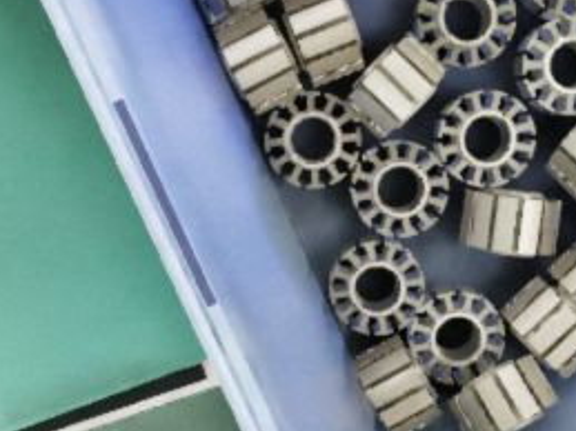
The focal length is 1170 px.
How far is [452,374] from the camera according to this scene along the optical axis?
0.226 metres

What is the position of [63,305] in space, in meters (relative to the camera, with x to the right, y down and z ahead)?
(-0.044, 0.018, 0.229)

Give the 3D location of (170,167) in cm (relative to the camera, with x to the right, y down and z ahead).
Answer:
(-1.7, -0.7, 17.0)

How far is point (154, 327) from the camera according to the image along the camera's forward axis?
9.01 inches

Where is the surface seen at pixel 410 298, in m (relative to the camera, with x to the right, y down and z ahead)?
(0.022, 0.015, 0.214)

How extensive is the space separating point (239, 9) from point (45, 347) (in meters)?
0.076

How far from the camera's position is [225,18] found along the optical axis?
21.8 cm

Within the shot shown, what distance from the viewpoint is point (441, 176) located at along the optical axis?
0.215 m

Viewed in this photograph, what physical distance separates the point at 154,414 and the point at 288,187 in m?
0.052

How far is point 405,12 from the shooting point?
22.1 cm

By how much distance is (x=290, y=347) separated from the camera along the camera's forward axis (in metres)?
0.190

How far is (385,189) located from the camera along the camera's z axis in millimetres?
223

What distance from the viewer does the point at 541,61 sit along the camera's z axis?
0.210m

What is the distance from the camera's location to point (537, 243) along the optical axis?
210mm

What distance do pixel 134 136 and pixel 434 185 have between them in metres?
0.067
